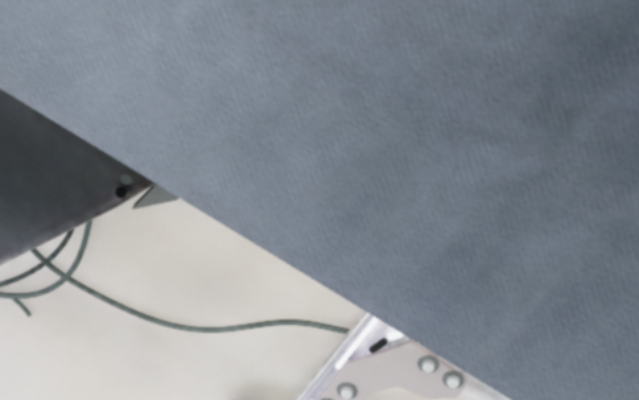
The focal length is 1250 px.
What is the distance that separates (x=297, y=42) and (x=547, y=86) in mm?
48

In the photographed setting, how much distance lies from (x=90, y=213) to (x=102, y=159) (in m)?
0.051

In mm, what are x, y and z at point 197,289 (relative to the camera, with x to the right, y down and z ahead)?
(-137, 100, 1399)

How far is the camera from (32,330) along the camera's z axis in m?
1.464

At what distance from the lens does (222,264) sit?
4.516 feet

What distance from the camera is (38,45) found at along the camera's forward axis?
25.1cm

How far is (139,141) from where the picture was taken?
26.0cm

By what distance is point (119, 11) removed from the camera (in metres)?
0.245

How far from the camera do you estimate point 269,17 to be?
241 millimetres

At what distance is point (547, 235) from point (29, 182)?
2.491 feet

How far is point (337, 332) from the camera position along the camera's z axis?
4.557 ft

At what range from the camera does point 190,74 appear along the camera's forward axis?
0.250 m

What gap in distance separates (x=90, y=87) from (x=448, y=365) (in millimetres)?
1021

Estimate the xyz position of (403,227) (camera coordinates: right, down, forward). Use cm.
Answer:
(1.7, 0.6, 26.2)

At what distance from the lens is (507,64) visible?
0.787ft

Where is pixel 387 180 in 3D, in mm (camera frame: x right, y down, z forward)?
(14, -4, 256)
